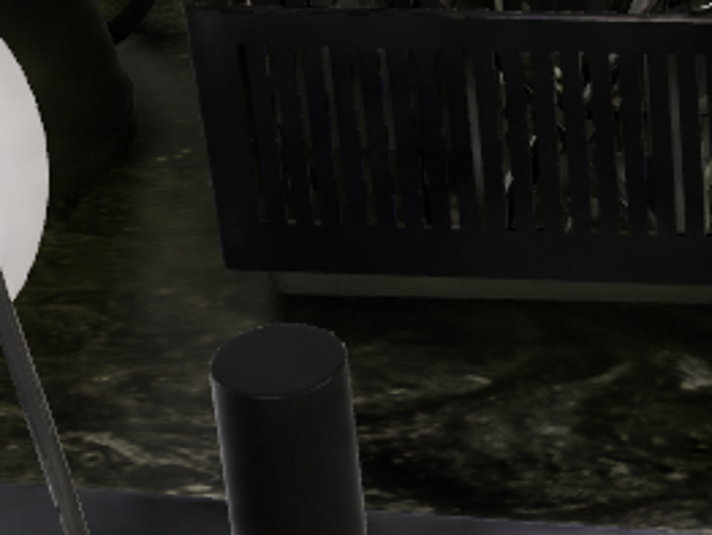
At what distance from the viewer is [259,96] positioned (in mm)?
1217

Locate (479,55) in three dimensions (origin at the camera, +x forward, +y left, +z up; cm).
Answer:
(119.0, -4.3, 7.4)

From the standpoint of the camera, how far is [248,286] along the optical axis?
1.346m

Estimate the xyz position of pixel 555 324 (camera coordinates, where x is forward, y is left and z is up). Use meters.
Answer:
(1.300, -0.076, -0.022)

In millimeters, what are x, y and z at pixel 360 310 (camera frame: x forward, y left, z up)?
(1322, -2, -17)

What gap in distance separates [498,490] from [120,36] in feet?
1.205

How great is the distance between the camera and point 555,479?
121.3 cm

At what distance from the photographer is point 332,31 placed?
1196 millimetres

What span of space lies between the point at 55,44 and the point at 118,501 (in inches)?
9.65

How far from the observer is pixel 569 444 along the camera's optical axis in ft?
4.038

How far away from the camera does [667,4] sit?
117.7 centimetres

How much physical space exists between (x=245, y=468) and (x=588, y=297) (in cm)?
68.8

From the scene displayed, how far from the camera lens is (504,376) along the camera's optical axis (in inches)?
50.12

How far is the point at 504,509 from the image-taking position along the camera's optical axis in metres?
1.200

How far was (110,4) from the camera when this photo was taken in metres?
1.536
